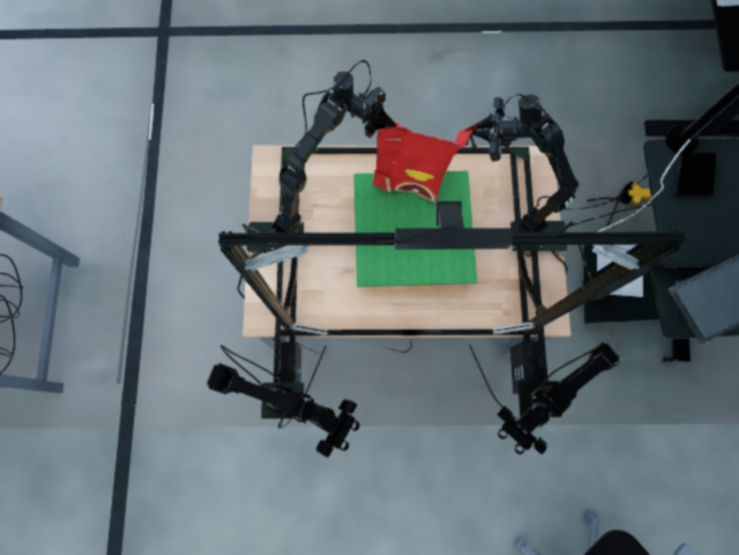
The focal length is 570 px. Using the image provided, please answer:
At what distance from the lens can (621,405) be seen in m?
2.812

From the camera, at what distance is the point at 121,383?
281.8cm

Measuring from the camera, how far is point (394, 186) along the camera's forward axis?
2.141 m

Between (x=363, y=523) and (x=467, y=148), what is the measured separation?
5.739ft

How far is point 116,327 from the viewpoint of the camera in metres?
2.886

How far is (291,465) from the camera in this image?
2.728 meters

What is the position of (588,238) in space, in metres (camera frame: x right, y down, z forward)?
(0.415, -0.073, 1.088)

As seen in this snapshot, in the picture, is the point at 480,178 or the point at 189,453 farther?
the point at 189,453

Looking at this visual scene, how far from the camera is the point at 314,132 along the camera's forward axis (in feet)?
5.746

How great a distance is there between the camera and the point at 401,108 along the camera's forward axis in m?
3.210

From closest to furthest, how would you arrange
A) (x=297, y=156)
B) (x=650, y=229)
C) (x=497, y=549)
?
1. (x=297, y=156)
2. (x=497, y=549)
3. (x=650, y=229)

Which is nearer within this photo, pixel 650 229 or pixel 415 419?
pixel 415 419

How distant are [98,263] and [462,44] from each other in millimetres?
2345

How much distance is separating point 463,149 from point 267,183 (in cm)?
79.8

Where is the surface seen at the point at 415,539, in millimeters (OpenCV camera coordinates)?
(211, 1209, 2652)

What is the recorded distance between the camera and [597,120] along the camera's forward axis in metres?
3.201

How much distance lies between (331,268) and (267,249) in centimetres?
25.7
